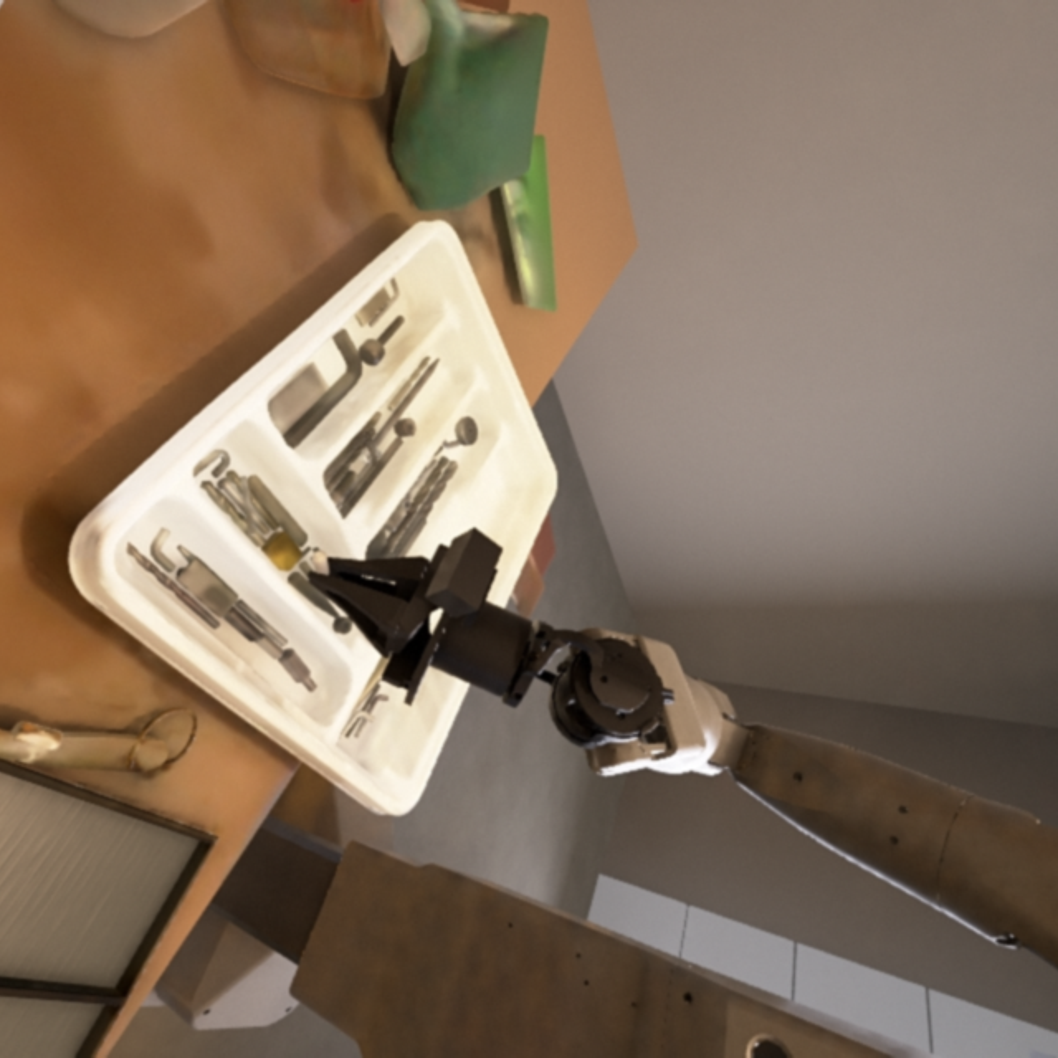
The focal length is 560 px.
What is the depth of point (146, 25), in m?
0.311
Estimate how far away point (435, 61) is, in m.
0.486
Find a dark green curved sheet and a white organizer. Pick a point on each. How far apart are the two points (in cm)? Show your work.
Dark green curved sheet: at (475, 76), depth ≈ 49.0 cm
White organizer: at (445, 295), depth ≈ 52.2 cm
Difference across the image ≈ 18.2 cm
Depth difference = 52.2 - 49.0 = 3.2 cm
Total distance = sqrt(difference across the image^2 + depth difference^2) = sqrt(18.2^2 + 3.2^2) = 18.5 cm
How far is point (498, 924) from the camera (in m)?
0.579
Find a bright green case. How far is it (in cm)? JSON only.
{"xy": [538, 225], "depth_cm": 68.2}
